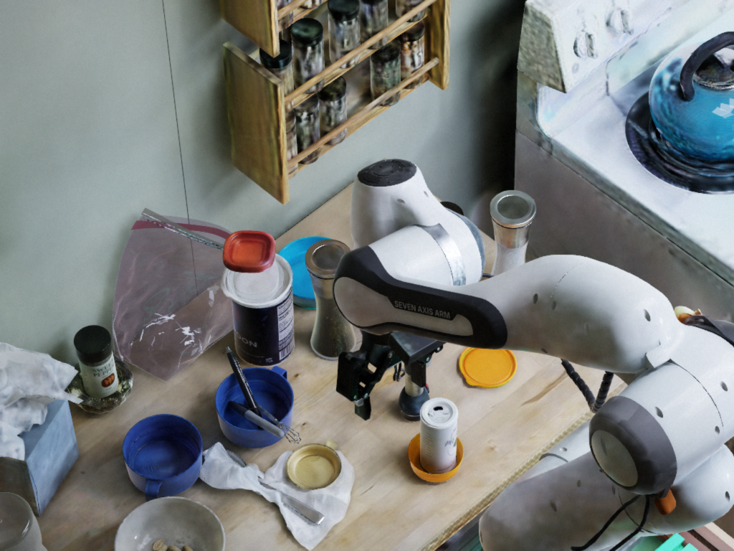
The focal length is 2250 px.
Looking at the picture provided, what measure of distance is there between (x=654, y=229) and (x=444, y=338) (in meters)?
0.974

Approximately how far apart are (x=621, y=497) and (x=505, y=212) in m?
0.740

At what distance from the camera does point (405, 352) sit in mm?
2601

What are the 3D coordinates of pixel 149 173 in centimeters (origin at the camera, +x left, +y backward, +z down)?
(28.9, -298.9, -13.5)

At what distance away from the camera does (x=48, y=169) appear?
9.256 ft

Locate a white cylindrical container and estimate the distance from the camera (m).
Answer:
(432, 444), 2.960 m

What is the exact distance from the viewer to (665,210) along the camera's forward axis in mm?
3302

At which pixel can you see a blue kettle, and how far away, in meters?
[682,101], 3.304 meters

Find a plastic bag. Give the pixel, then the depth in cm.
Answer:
(178, 316), 309.7 cm

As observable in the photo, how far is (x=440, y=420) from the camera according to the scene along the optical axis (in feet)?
9.642

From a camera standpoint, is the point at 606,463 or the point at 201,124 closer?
the point at 606,463

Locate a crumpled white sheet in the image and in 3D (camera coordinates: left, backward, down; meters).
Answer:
(212, 471), at (0.206, -2.999, 0.261)

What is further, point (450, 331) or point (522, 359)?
point (522, 359)

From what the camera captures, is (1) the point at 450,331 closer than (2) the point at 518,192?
Yes

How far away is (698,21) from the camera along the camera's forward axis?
11.700 feet

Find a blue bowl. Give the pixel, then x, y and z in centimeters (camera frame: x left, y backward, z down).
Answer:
[158, 445], at (28.2, -304.8, 23.0)

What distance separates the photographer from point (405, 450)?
3.041 m

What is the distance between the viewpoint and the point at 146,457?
3.036m

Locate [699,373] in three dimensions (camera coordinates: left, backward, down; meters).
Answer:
(-0.335, -2.267, 0.099)

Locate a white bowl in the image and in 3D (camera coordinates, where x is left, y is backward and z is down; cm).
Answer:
(162, 516), at (26.8, -294.8, 31.5)

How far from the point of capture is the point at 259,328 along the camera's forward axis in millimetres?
3064

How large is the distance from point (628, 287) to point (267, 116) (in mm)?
812

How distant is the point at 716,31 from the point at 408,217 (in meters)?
1.164
